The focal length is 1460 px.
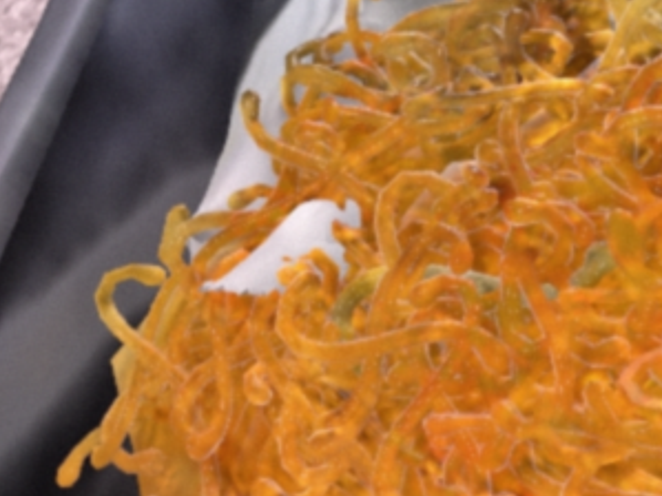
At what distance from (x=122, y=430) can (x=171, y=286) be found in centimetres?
3.7

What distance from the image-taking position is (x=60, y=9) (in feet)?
1.18

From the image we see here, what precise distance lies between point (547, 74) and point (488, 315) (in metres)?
0.06

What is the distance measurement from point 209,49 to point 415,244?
0.368 feet

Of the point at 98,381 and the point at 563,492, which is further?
the point at 98,381

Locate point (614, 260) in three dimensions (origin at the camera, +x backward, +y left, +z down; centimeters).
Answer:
(-30.1, -5.8, 0.2)

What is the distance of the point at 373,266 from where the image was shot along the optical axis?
33.0cm

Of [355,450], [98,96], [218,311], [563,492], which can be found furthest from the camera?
[98,96]

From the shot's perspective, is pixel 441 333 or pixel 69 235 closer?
pixel 441 333

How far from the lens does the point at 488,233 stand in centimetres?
32.0

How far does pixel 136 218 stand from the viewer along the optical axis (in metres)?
0.39

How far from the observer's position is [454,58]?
1.151 feet

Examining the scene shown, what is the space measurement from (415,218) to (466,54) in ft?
0.15

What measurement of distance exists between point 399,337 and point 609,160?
0.06 m

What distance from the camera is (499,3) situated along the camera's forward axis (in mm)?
355

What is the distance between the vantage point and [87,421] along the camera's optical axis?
1.259 feet

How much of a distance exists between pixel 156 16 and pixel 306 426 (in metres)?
0.12

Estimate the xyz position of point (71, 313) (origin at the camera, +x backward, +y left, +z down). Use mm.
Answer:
(-370, 66, 17)

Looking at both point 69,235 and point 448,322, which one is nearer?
point 448,322

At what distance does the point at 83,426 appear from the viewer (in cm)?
38.2

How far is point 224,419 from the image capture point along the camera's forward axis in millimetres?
327

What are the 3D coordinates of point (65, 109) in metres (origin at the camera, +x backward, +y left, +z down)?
(-0.352, 0.065, -0.034)

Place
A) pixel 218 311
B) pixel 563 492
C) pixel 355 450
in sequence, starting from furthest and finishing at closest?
pixel 218 311
pixel 355 450
pixel 563 492
